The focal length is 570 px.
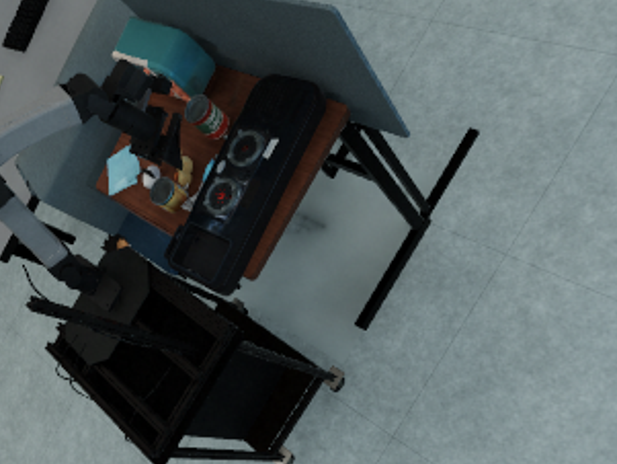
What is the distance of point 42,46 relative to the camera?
69.69 inches

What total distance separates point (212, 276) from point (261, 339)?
55.7 cm

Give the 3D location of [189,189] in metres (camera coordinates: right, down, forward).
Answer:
(-0.276, -0.097, 1.334)

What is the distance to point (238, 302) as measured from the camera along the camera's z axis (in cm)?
191.1

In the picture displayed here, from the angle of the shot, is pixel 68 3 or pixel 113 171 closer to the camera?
pixel 113 171

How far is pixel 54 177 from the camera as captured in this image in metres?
1.50

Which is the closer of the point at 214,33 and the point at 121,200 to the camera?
the point at 214,33

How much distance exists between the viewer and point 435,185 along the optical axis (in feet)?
5.95

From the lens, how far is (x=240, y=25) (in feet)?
3.80

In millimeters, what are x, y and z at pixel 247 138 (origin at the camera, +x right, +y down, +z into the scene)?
(-132, -194, 1248)

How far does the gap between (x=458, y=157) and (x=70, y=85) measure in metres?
1.16

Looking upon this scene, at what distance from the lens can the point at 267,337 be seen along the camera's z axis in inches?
67.09

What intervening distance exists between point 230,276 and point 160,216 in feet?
0.99

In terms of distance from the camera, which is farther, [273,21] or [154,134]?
[154,134]

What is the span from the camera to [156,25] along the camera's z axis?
1336 millimetres

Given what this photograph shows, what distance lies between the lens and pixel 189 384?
45.88 inches

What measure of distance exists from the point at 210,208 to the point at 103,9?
686 mm
